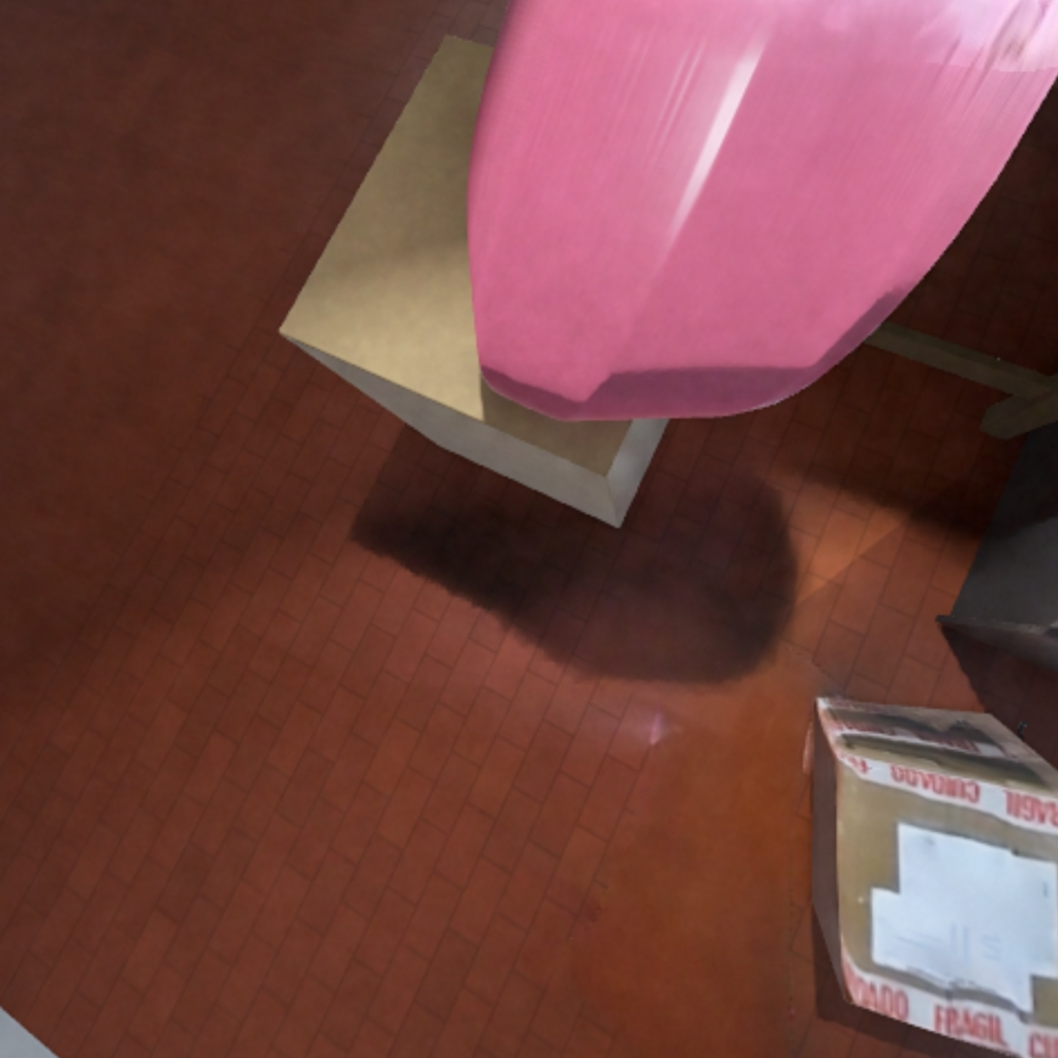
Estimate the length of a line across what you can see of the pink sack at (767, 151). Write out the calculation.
True size ≈ 41.3 cm
Opposite edges: (483, 86), (981, 201)
Size in pixels = √((981 - 483)² + (201 - 86)²) = 511 px
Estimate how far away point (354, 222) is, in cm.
72.3
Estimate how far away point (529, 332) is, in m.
0.485
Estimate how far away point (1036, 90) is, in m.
0.314
